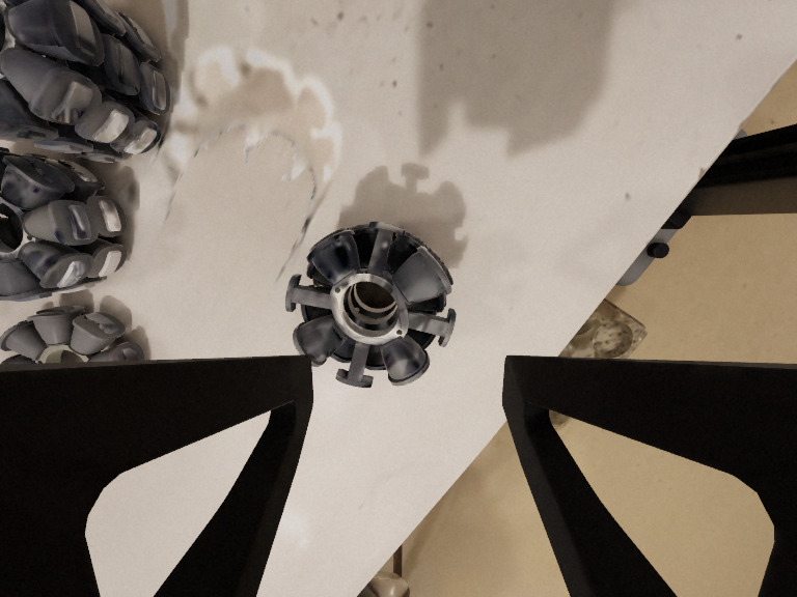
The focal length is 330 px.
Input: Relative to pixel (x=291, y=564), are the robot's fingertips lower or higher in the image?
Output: higher
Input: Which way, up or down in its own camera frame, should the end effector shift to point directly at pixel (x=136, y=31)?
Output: up
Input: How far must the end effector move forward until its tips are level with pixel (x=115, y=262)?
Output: around 0.143 m
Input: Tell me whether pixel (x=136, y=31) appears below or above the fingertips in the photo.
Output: above
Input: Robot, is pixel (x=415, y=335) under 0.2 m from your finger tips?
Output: yes
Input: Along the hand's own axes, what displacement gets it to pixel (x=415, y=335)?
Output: right 0.008 m; down 0.024 m; forward 0.105 m
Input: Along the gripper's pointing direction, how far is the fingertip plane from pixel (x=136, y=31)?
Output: around 0.136 m
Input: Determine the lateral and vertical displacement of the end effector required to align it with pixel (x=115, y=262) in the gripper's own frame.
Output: left 0.194 m; up 0.015 m
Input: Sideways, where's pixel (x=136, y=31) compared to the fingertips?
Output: left 0.152 m
